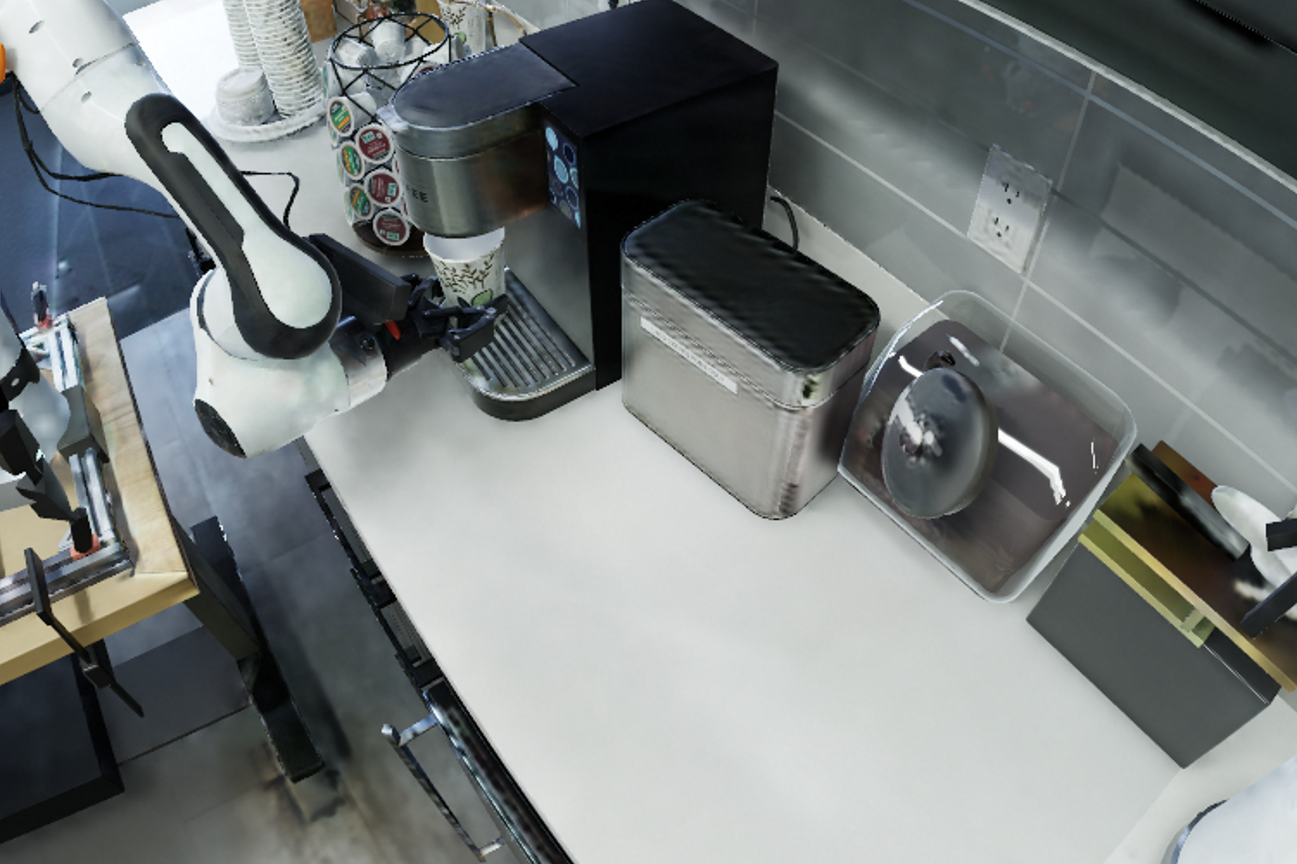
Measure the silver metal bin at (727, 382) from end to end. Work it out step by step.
Physical size: about 24.8 cm
Opposite edges: (621, 285), (847, 426)
Apparent size = sqrt((847 - 621)^2 + (426 - 285)^2) = 266 px
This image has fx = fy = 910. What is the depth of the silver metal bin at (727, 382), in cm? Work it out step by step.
Distance from the camera = focal length * physical size / apparent size = 910 * 24.8 / 266 = 84.8 cm
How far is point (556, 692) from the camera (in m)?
0.740
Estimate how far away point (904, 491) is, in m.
0.757
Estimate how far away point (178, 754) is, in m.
1.468
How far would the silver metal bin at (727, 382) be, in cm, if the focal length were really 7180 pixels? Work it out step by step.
Distance from the camera = focal length * physical size / apparent size = 7180 * 24.8 / 266 = 669.4 cm
